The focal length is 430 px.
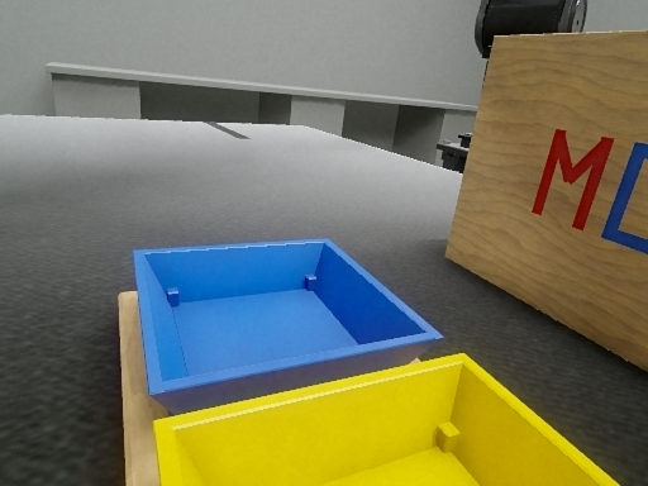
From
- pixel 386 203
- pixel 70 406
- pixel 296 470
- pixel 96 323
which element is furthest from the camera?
pixel 386 203

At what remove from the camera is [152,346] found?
78 mm

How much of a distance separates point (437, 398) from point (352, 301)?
0.040 metres

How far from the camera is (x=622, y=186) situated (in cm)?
13.0

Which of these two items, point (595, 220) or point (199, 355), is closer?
point (199, 355)

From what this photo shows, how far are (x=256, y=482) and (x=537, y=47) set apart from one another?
16.0 cm

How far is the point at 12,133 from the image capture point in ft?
1.221

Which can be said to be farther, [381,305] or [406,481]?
[381,305]

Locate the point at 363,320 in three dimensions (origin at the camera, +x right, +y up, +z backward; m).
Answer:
(0.010, -0.020, -0.110)

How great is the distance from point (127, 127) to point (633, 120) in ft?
1.558

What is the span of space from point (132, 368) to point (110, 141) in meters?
0.350

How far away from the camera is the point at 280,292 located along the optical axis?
0.424 ft

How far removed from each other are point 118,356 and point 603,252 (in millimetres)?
147

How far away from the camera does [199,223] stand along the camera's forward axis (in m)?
0.212

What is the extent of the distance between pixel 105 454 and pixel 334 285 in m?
0.068

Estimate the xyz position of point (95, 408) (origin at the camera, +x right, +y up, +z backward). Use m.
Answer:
(-0.051, -0.037, -0.095)

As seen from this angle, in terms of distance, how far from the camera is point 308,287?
0.132 m

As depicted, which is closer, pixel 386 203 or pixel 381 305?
pixel 381 305

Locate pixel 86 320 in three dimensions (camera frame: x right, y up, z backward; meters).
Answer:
(-0.069, -0.023, -0.125)

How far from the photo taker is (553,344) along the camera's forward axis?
0.140 meters

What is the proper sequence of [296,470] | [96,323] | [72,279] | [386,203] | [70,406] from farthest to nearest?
1. [386,203]
2. [72,279]
3. [96,323]
4. [70,406]
5. [296,470]

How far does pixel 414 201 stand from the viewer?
11.75 inches

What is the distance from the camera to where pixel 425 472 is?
0.074m
